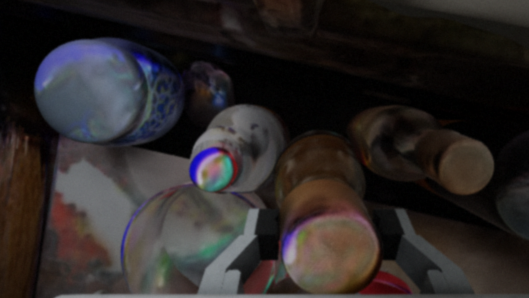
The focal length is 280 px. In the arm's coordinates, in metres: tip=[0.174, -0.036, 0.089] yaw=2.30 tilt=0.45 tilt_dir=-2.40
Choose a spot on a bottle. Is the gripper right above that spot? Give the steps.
Bottle: pixel (379, 139)
Where the gripper would land: (317, 176)
Error right in the image ≈ 0.054 m
Error up in the image ≈ 0.030 m
Image right, in the arm's axes = (cos(yaw), sin(yaw)) = (cos(2.30), sin(2.30)) = (-0.666, 0.746)
Image up, in the arm's axes = (-sin(yaw), cos(yaw)) = (-0.746, -0.666)
Move = error right * image right + error up * image up = 0.054 * (-0.666, 0.746) + 0.030 * (-0.746, -0.666) = (-0.058, 0.020) m
New position = tip + move = (0.174, -0.036) + (-0.058, 0.020) = (0.116, -0.016) m
Length of the move = sqrt((-0.058)^2 + 0.020^2) = 0.061 m
Lined up (within 0.02 m)? 0.061 >= 0.02, so no
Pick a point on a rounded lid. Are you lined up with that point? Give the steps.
Rounded lid: pixel (69, 96)
Where the gripper would land: (317, 176)
Error right in the image ≈ -0.243 m
Error up in the image ≈ 0.067 m
Image right, in the arm's axes = (cos(yaw), sin(yaw)) = (cos(2.30), sin(2.30)) = (-0.666, 0.746)
Image up, in the arm's axes = (-sin(yaw), cos(yaw)) = (-0.746, -0.666)
Move = error right * image right + error up * image up = -0.243 * (-0.666, 0.746) + 0.067 * (-0.746, -0.666) = (0.112, -0.226) m
New position = tip + move = (0.174, -0.036) + (0.112, -0.226) = (0.286, -0.262) m
Length of the move = sqrt(0.112^2 + (-0.226)^2) = 0.252 m
Lined up (within 0.02 m)? 0.252 >= 0.02, so no
